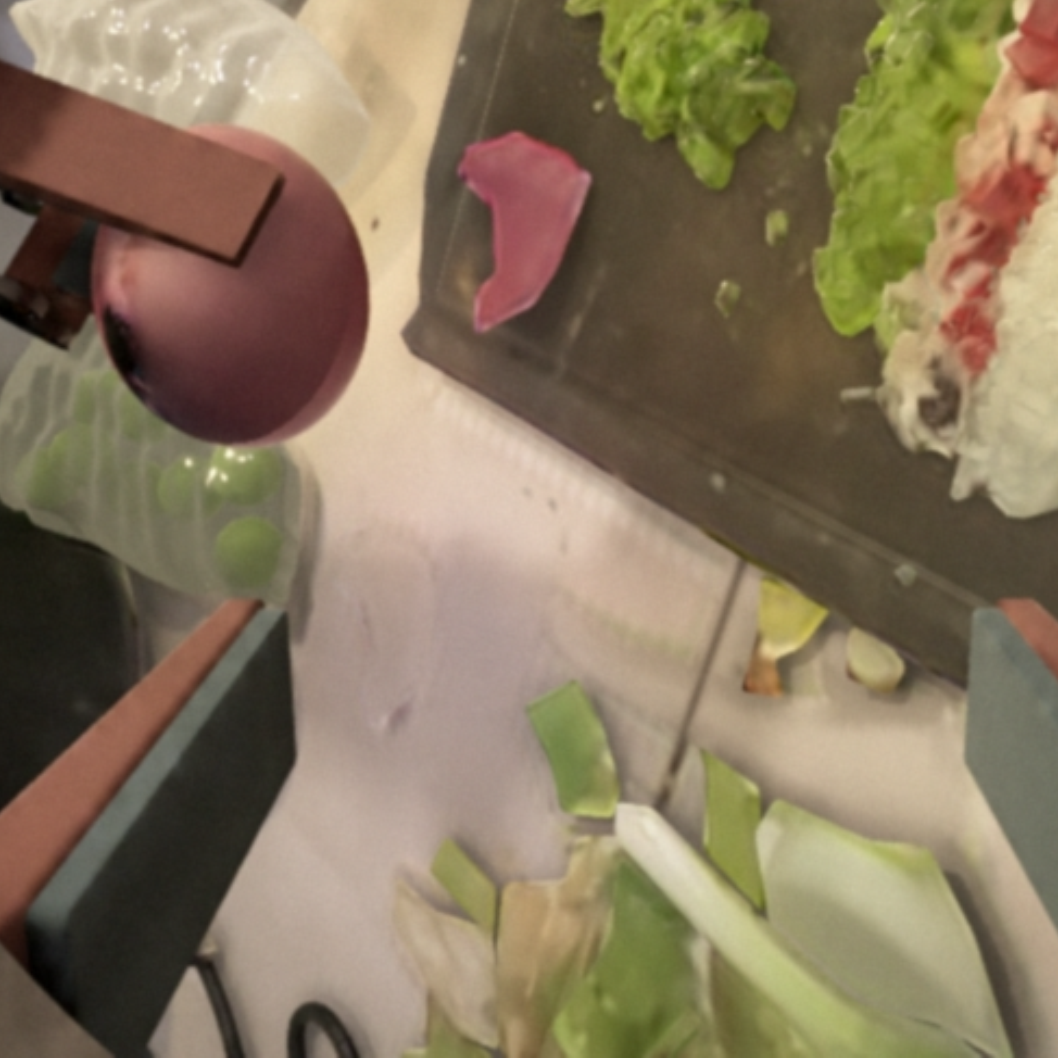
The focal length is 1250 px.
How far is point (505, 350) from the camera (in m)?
0.36
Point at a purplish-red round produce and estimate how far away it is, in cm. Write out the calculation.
Location: (294, 333)
Edge pixels: (141, 401), (332, 186)
Span in pixels = sqrt((332 - 141)**2 + (401 - 186)**2) = 288 px
Physical span ~ 5.7 cm
Depth = focal length * physical span / span in pixels = 1250 * 5.7 / 288 = 24.7 cm
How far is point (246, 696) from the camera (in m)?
0.13
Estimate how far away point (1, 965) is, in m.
0.07
